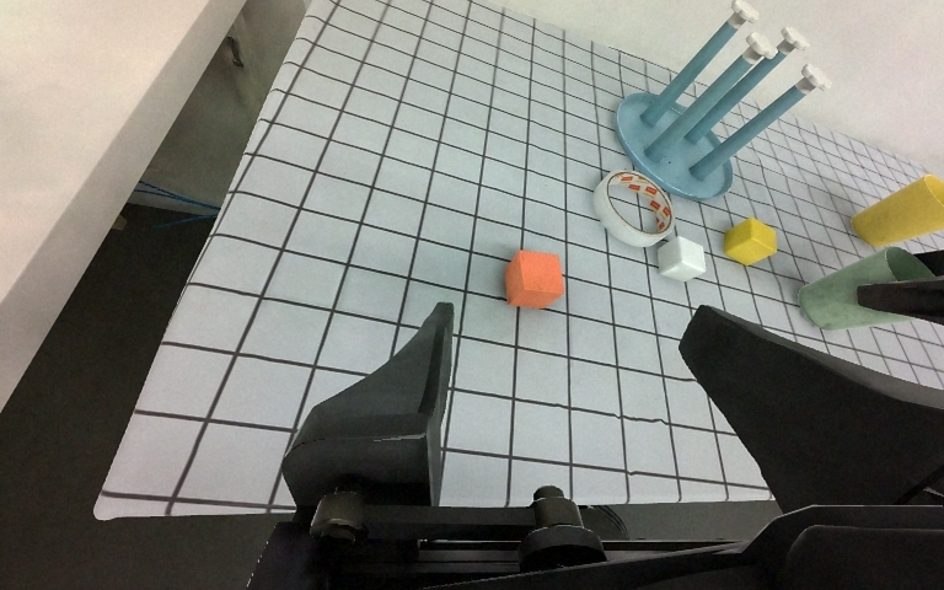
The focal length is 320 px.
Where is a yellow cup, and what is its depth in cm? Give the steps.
Pixel: (900, 208)
Endpoints: (891, 194), (915, 237)
Span in pixels = √((915 - 891)² + (237 - 194)²) = 49 px
Physical span ≈ 6.6 cm
Distance = focal length · physical span / span in pixels = 320 · 6.6 / 49 = 43.1 cm
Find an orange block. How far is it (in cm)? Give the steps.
Pixel: (531, 282)
Endpoints: (505, 279), (562, 279)
Span in pixels = 562 - 505 = 57 px
Physical span ≈ 4.7 cm
Distance = focal length · physical span / span in pixels = 320 · 4.7 / 57 = 26.4 cm
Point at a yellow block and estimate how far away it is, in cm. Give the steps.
Pixel: (756, 235)
Endpoints: (739, 223), (758, 260)
Span in pixels = √((758 - 739)² + (260 - 223)²) = 42 px
Physical span ≈ 4.7 cm
Distance = focal length · physical span / span in pixels = 320 · 4.7 / 42 = 35.8 cm
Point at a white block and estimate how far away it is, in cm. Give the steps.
Pixel: (672, 258)
Endpoints: (679, 236), (683, 281)
Span in pixels = √((683 - 679)² + (281 - 236)²) = 45 px
Physical span ≈ 4.7 cm
Distance = focal length · physical span / span in pixels = 320 · 4.7 / 45 = 33.4 cm
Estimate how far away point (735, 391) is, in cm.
10.2
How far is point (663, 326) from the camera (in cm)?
31.1
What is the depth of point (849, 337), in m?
0.385
